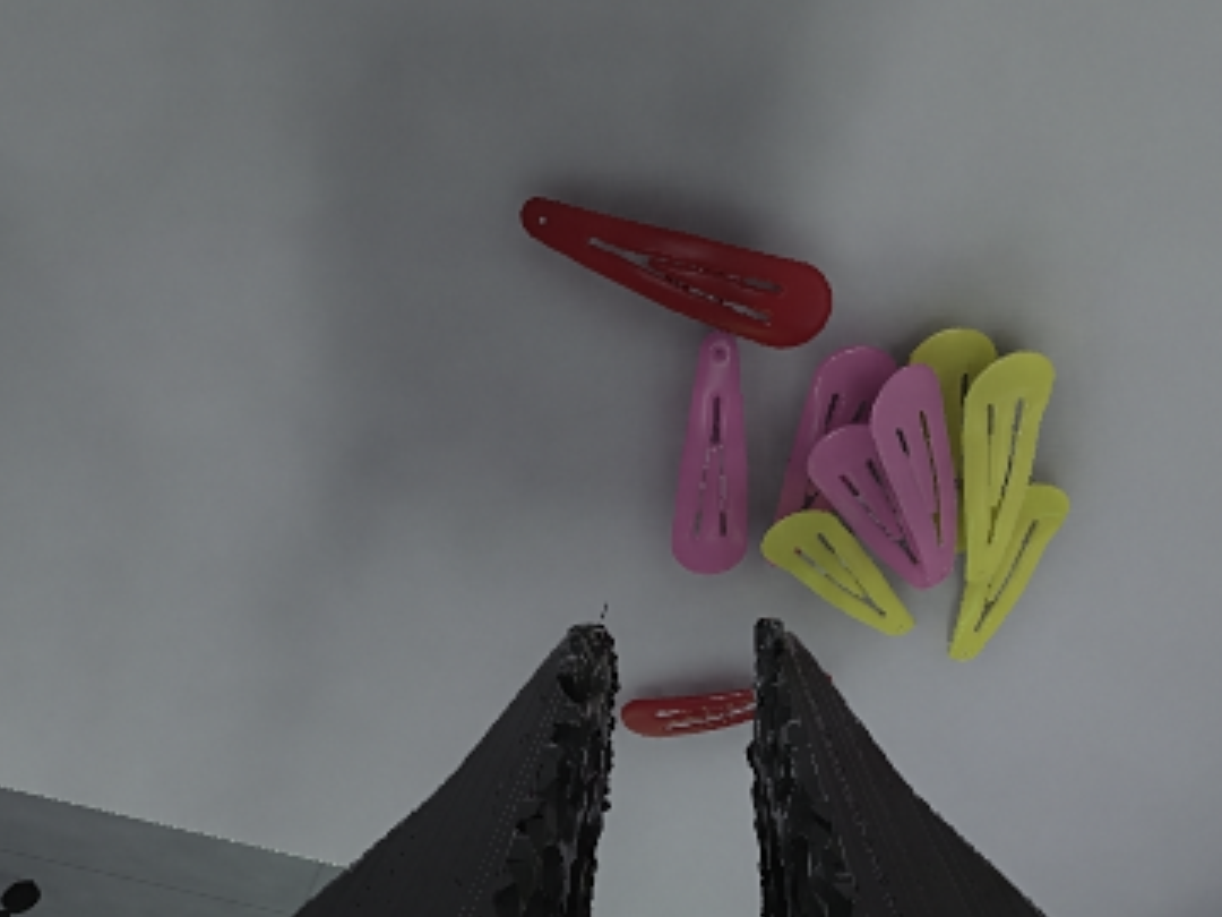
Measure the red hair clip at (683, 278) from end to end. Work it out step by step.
Physical size: about 4.1 cm
Edge pixels: (543, 243), (831, 315)
Apparent size = sqrt((831 - 543)^2 + (315 - 243)^2) = 297 px
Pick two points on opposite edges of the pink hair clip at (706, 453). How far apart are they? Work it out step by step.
Physical size: about 1.0 cm
Edge pixels: (682, 453), (746, 453)
Apparent size = 746 - 682 = 64 px
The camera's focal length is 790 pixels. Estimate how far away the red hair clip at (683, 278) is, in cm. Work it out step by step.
Depth = focal length * physical size / apparent size = 790 * 4.1 / 297 = 10.9 cm
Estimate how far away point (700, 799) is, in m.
0.187
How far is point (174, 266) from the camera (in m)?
0.112
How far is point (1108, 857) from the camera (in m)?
0.203
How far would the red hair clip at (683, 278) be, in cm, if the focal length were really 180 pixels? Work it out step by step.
Depth = focal length * physical size / apparent size = 180 * 4.1 / 297 = 2.5 cm
